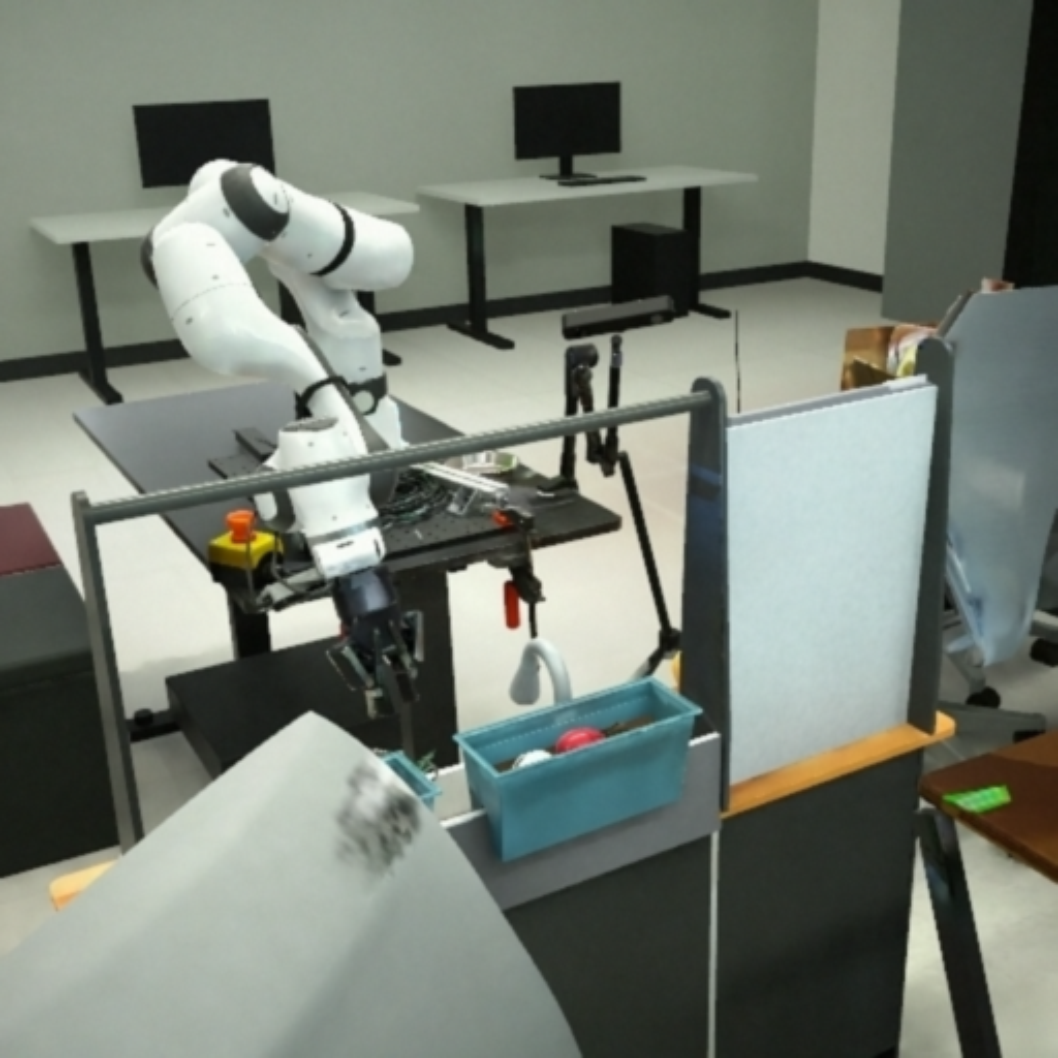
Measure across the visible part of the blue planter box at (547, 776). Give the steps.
Actual span ≈ 25.4 cm
Edge pixels: (471, 800), (690, 734)
Span in pixels = sqrt((690 - 471)^2 + (800 - 734)^2) = 229 px
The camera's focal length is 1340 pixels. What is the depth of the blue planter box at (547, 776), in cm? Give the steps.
Distance = focal length * actual span / span in pixels = 1340 * 25.4 / 229 = 148.6 cm
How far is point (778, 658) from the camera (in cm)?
163.1
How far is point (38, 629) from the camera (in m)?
2.532
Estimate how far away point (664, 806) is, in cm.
156.0
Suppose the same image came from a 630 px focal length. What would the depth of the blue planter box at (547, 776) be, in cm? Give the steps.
Distance = focal length * actual span / span in pixels = 630 * 25.4 / 229 = 69.9 cm
